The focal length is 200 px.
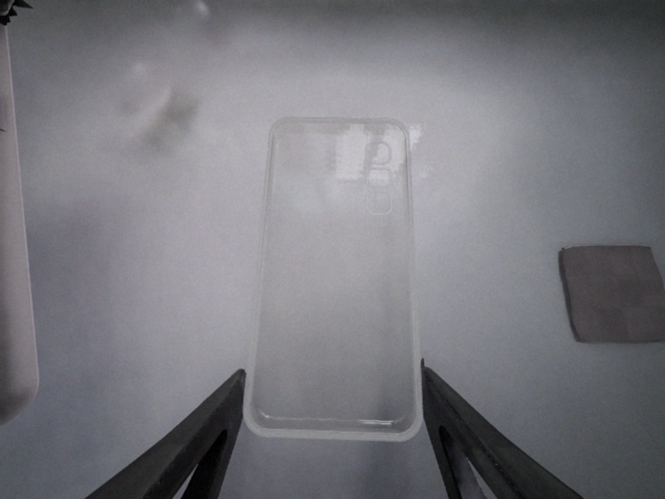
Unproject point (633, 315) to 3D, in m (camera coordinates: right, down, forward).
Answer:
(0.191, 0.042, 0.126)

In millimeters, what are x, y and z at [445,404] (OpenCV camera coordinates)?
(39, 53, 68)

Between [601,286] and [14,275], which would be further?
[601,286]

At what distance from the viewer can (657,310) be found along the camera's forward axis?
128mm

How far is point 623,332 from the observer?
0.124 metres

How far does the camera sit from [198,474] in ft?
0.219

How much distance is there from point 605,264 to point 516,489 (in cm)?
17.0

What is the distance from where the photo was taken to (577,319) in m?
0.125

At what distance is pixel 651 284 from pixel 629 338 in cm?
4.1

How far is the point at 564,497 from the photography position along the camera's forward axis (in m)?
0.041

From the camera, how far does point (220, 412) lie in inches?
2.63

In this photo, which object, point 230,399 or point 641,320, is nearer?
point 230,399

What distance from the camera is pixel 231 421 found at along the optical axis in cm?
7.5

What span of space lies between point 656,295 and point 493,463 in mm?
191

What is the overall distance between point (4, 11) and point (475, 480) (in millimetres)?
202

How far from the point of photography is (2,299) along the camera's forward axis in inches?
1.96

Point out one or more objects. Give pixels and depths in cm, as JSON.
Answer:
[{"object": "clear phone case", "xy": [334, 188], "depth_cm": 10.9}, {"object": "grey cloth", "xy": [624, 273], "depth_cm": 13.0}]
